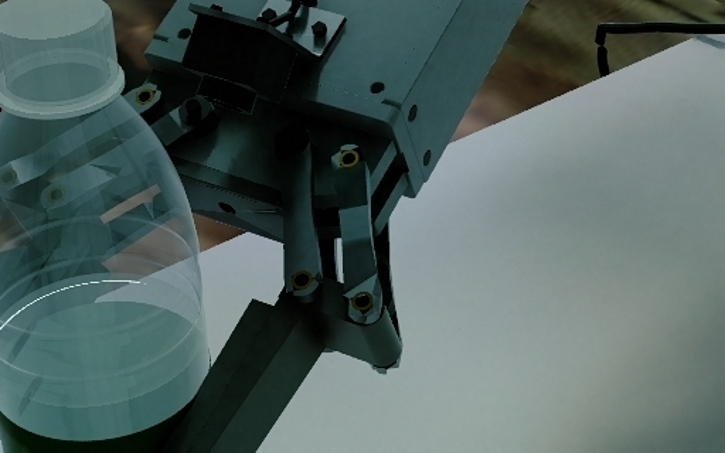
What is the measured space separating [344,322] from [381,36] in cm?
9.4

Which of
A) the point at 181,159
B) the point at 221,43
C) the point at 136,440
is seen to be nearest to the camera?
the point at 136,440

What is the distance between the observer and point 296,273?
16.65 inches

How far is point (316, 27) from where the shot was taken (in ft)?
1.511

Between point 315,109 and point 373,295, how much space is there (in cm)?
6.9

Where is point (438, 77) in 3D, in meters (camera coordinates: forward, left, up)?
(0.460, -0.023, 0.045)

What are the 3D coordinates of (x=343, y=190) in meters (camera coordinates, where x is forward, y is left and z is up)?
(0.438, 0.005, 0.010)

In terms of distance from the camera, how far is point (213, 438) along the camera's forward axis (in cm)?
40.6

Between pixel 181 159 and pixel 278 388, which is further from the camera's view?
pixel 181 159

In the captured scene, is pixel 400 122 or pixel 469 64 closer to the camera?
pixel 400 122

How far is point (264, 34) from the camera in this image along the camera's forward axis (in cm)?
42.9

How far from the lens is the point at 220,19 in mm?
434

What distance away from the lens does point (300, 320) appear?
1.383ft

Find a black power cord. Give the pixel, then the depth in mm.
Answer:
[698,30], 870 mm

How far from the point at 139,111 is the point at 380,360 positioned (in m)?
0.111

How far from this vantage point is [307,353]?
0.432 meters

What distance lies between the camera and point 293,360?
1.399 ft

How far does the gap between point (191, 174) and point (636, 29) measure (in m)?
0.499
